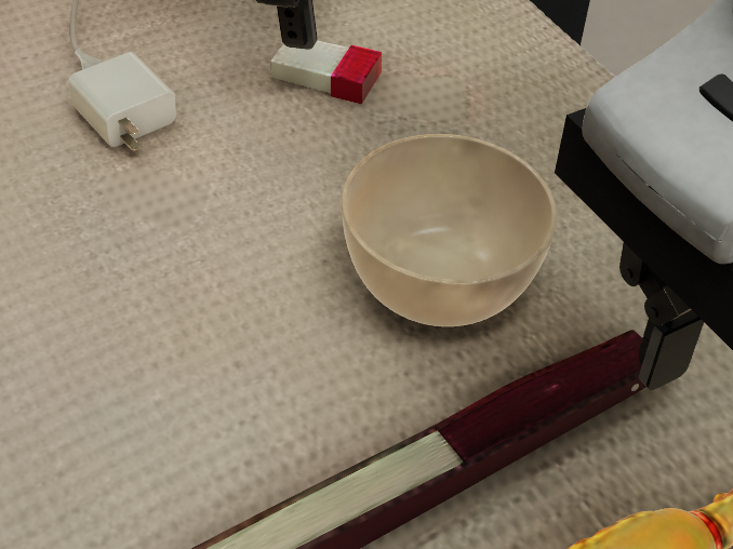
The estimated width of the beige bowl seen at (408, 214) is 11 centimetres.
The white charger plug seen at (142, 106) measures 5 centimetres across.
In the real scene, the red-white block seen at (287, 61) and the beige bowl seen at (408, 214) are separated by 17 centimetres, point to point.
